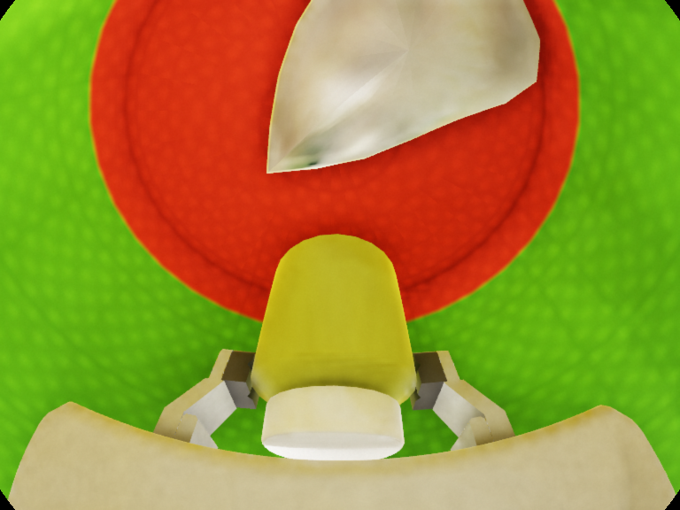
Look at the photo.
[request] Is the separation between point 490,394 and the camera under 30 cm?
[reply] Yes.
[request] Can you measure point 234,281 to point 574,372, in centimetres?
[reply] 20.2
[request] Point 471,240 is how far from point 432,81, in centimetres?
[reply] 10.0
